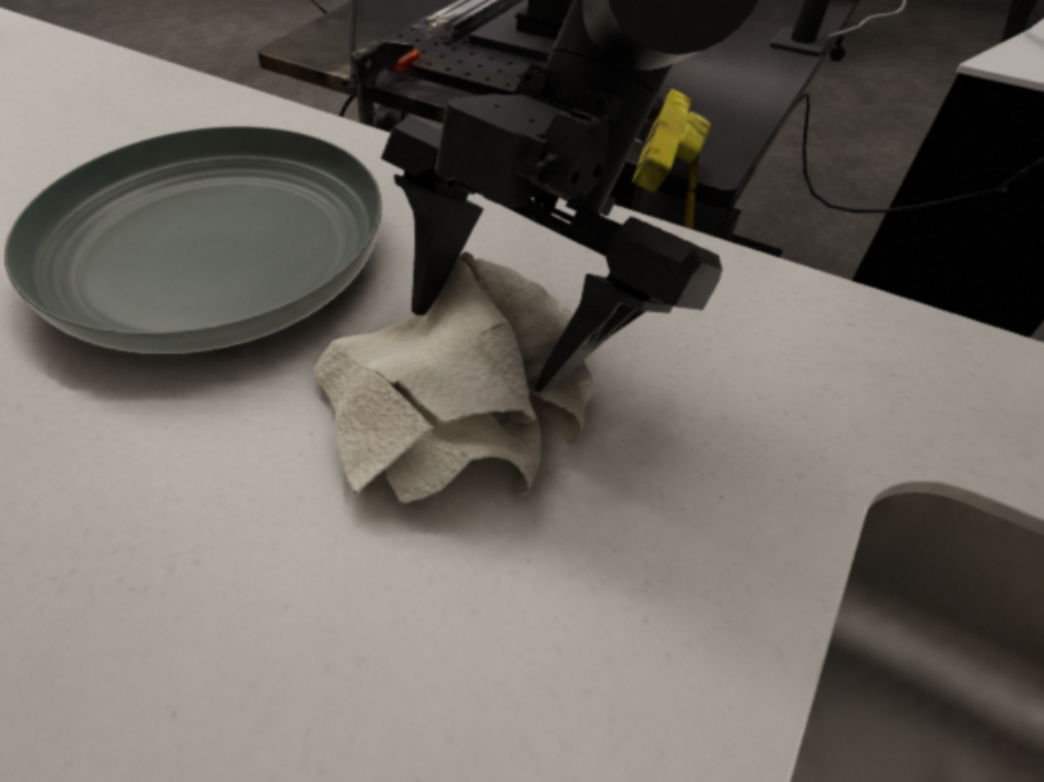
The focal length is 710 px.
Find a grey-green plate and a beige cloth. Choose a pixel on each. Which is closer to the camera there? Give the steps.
Grey-green plate: pixel (135, 270), depth ≈ 49.3 cm
Beige cloth: pixel (444, 392), depth ≈ 35.8 cm
Compare the depths: 35.8 < 49.3
Closer to the camera: beige cloth
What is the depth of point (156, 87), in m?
0.712
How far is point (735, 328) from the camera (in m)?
0.455
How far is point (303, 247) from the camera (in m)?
0.510
